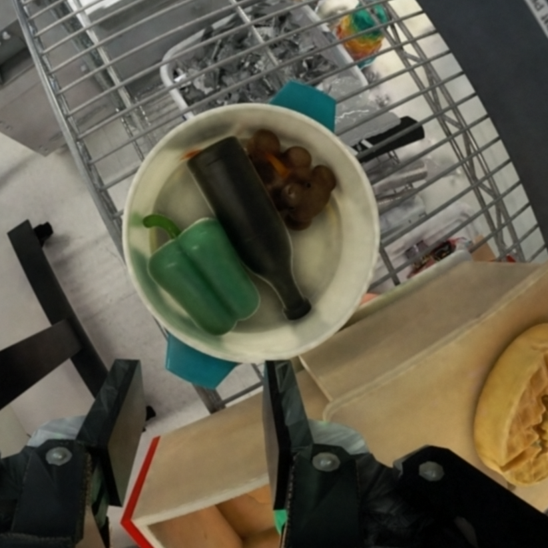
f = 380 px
Between the spot at pixel column 246, row 449 and the black toy bottle at pixel column 224, row 187, what's the distance? Report lengths in m. Tell me briefly.
Answer:
0.131 meters or so.
Depth estimate for the black toy bottle at pixel column 224, row 187, please. Report lengths in m. Tell me briefly.
Answer:
Depth: 0.190 meters.
From this vantage point, how far off is the round waffle at pixel column 533, row 437? Report lengths in m. Tell me briefly.
Answer:
It's roughly 0.123 meters from the lens.
Along the viewing direction, how far away is the green bell pepper at pixel column 185, row 259? Report lengths in m. Tell me briefly.
Answer:
The green bell pepper at pixel column 185, row 259 sits about 0.184 meters away.
Along the viewing direction, how far away is the spot at pixel column 361, row 404? Report lengths in m. Tell me briefly.
Answer:
Somewhere near 0.135 meters.
